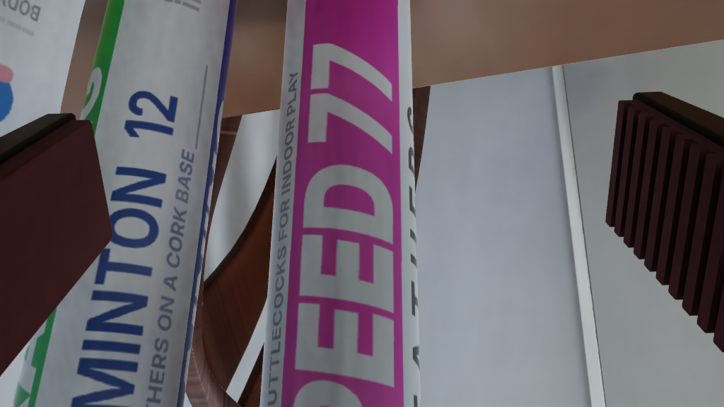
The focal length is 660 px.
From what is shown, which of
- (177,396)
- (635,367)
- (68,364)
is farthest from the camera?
(635,367)

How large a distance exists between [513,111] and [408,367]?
1319mm

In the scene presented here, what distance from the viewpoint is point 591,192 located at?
4.502ft

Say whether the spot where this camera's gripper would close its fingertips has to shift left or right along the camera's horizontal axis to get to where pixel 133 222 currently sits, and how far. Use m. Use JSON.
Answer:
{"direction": "left", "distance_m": 0.095}

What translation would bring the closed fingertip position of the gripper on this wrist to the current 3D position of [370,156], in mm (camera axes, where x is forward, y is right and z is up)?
(175, 5, 11)

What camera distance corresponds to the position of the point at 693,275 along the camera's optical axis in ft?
0.276

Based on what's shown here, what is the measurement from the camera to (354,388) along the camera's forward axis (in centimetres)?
25.6

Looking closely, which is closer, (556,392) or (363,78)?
(363,78)

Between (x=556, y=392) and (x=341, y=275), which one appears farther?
(x=556, y=392)

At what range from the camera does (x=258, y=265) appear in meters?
0.684

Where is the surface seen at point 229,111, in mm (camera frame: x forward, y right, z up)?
(519, -104, 72)

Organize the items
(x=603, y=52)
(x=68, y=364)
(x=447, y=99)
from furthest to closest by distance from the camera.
(x=447, y=99) → (x=603, y=52) → (x=68, y=364)

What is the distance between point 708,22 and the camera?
0.413 meters

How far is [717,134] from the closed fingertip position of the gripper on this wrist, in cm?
6.1

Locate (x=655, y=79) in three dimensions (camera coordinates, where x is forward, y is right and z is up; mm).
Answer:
(1425, 629, 266)

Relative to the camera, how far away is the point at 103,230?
111 mm

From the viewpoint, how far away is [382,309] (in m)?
0.273

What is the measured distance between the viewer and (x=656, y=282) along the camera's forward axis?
1263mm

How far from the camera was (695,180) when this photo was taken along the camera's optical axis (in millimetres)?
83

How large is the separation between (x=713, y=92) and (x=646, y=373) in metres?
0.602

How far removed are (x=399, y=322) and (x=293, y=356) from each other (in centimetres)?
4.6

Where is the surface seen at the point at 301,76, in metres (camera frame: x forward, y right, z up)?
(0.322, -0.029, 0.062)

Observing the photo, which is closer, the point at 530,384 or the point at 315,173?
the point at 315,173

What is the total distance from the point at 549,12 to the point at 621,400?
39.14 inches

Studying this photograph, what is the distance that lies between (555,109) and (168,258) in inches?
52.41

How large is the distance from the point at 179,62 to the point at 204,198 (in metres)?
0.067

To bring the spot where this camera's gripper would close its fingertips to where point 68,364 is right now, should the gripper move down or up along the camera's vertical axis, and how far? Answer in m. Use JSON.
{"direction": "down", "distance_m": 0.072}
